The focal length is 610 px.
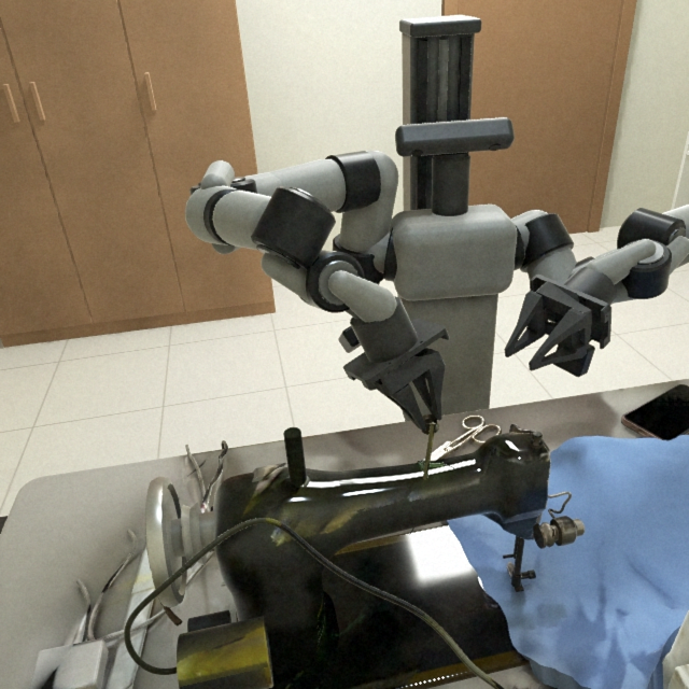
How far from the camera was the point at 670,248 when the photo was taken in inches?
28.65

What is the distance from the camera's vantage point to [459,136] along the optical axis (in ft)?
2.987

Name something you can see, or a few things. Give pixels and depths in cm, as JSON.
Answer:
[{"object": "black sewing machine", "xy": [337, 530], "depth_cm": 51.4}, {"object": "steel scissors", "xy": [467, 436], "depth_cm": 86.3}, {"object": "cord", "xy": [449, 638], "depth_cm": 45.3}]

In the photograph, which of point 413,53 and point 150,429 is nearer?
point 413,53

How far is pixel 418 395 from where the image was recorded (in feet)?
3.723

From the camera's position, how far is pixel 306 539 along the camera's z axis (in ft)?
1.654

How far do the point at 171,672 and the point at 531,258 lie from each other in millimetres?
791

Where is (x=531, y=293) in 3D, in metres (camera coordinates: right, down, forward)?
(0.220, -0.060, 0.714)

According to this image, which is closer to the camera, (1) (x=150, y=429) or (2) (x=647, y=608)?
(2) (x=647, y=608)

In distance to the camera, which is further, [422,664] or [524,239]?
[524,239]

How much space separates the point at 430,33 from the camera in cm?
92.3

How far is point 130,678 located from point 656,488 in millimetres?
608

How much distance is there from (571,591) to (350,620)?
9.08 inches

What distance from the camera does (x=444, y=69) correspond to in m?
0.958

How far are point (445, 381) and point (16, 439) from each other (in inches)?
65.43

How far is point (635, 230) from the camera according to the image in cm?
75.1

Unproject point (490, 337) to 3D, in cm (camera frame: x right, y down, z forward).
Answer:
(26.0, -1.2, 108.3)

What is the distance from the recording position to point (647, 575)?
0.637 metres
